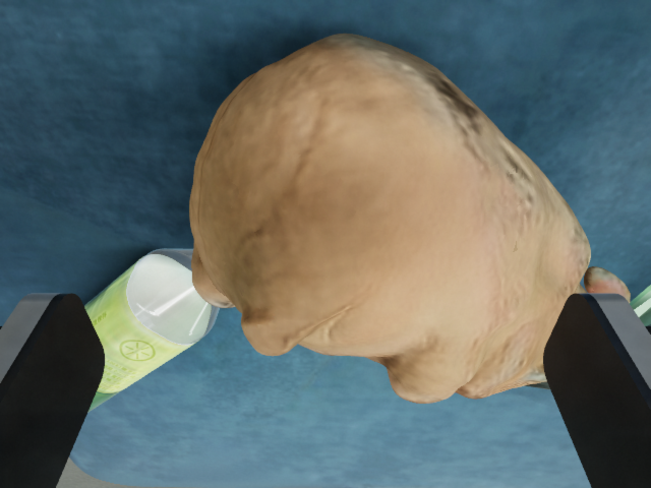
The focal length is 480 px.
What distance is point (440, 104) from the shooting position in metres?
0.16

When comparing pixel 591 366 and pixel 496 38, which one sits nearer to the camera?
pixel 591 366

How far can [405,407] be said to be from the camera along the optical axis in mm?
443

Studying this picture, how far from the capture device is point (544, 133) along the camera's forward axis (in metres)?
0.26

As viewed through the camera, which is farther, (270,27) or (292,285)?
(270,27)

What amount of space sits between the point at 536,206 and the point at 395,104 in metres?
0.07

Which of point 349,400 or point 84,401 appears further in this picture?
point 349,400

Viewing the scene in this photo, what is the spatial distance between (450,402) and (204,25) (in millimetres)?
368

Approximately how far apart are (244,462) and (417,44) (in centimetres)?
46.4

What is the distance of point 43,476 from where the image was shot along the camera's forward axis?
0.07m

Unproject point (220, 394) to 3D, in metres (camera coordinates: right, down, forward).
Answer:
(-0.096, 0.137, 0.432)

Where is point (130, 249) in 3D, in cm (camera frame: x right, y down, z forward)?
(-12.9, 0.4, 31.6)

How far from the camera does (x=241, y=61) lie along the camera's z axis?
0.23 metres

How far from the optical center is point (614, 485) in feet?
0.23

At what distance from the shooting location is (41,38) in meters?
0.23

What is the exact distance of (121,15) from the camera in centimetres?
22.0

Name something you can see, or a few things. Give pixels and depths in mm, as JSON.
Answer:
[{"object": "brown animal toy", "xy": [286, 223], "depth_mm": 148}]

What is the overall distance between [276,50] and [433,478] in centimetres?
50.0
